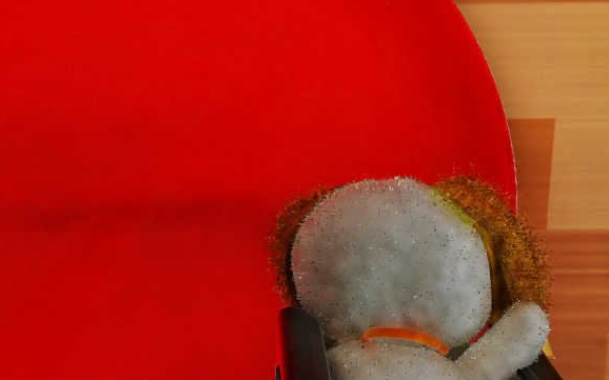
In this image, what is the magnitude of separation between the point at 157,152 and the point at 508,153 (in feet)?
0.282

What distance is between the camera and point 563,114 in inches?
8.92

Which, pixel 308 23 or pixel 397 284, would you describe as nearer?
pixel 397 284

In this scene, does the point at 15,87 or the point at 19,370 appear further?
the point at 19,370

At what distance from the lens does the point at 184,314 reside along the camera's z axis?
0.231 metres

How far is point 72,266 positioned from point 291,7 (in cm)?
8.8

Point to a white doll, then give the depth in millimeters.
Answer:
[398,304], 142 millimeters

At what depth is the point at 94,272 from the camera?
0.743ft

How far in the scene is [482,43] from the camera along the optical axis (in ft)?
0.725

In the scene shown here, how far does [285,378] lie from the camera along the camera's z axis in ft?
0.449

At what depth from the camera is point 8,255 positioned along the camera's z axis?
22.5 centimetres

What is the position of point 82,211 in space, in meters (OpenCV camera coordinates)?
(-0.057, 0.005, 0.222)

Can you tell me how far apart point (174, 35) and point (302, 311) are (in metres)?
0.087

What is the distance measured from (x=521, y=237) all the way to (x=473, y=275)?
0.013 m

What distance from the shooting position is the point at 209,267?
0.228 meters

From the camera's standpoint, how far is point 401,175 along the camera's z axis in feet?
0.741

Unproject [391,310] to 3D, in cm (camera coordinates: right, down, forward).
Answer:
(1.4, 2.0, 14.3)

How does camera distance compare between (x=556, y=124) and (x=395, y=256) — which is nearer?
(x=395, y=256)
